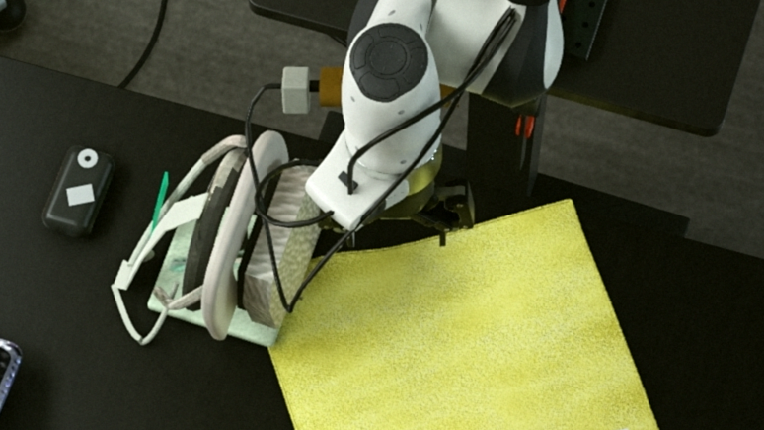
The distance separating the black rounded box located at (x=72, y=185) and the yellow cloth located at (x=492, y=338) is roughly 0.5 metres.
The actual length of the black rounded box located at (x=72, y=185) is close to 0.1 metres.
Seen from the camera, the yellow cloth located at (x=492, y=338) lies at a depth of 2.5 metres.
